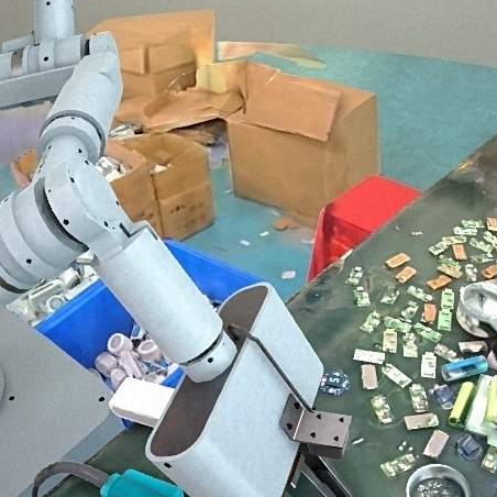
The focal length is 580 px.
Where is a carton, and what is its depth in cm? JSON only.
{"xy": [318, 134], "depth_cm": 184.6}
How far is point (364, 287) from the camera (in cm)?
69.7
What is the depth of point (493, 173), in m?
0.90
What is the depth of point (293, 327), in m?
0.42
